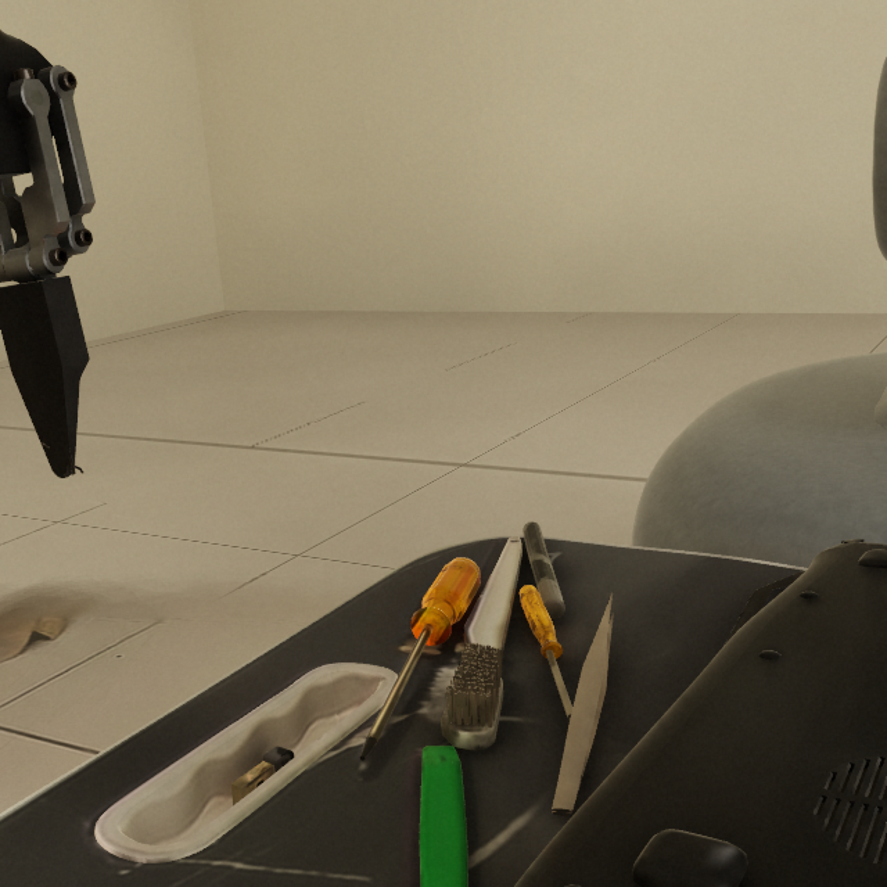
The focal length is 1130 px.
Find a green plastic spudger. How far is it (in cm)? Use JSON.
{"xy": [449, 862], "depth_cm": 26.3}
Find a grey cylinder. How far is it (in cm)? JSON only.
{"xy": [550, 596], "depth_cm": 40.3}
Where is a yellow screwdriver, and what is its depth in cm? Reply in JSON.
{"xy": [433, 620], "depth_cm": 38.4}
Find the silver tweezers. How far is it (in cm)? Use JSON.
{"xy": [588, 688], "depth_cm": 33.3}
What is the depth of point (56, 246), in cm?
33.7
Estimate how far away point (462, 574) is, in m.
0.42
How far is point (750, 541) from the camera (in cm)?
58.2
